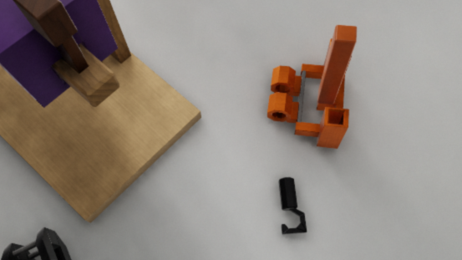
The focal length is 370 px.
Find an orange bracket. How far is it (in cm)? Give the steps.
Pixel: (285, 78)
Opposite edges: (271, 80), (344, 87)
Span in the image = sqrt((344 - 271)**2 + (87 - 80)**2) = 73 px
Physical span ~ 6.3 cm
Distance = focal length * physical span / span in the image = 370 * 6.3 / 73 = 31.9 cm
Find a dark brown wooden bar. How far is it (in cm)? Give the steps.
Pixel: (34, 1)
Opposite edges: (44, 36), (70, 17)
Span in the image = sqrt((70 - 44)**2 + (36 - 17)**2) = 32 px
Physical span ~ 1.3 cm
Distance = focal length * physical span / span in the image = 370 * 1.3 / 32 = 15.0 cm
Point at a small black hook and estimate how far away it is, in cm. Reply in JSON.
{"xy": [286, 188], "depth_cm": 29.2}
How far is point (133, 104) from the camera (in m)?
0.31
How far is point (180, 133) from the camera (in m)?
0.31
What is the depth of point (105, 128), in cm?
30.1
